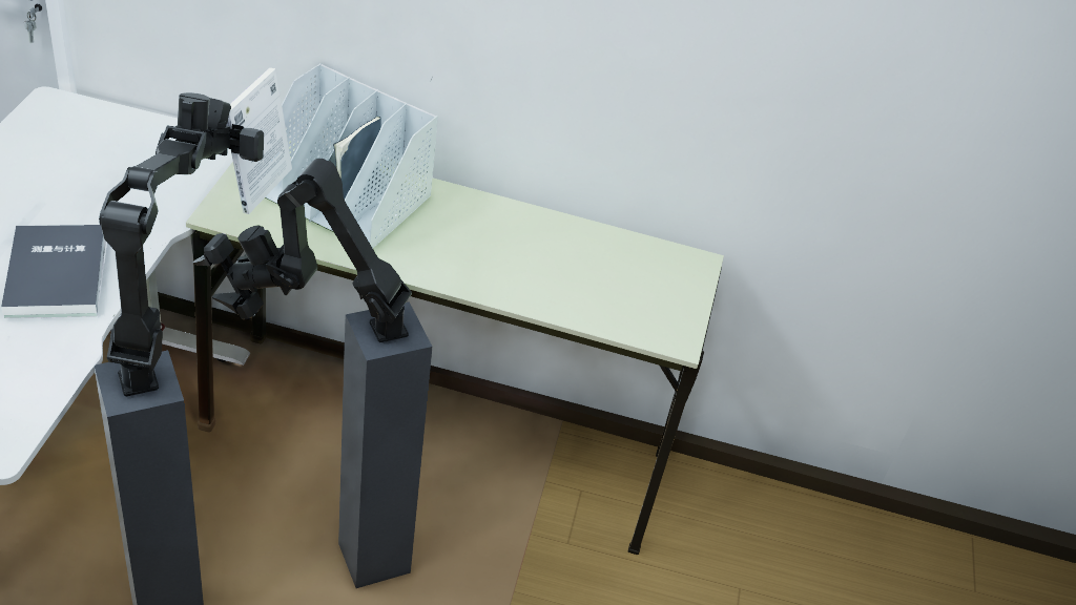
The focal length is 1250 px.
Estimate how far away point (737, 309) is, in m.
3.140
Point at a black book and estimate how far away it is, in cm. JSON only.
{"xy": [62, 265], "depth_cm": 264.6}
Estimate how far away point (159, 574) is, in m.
2.668
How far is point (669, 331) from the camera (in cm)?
278.5
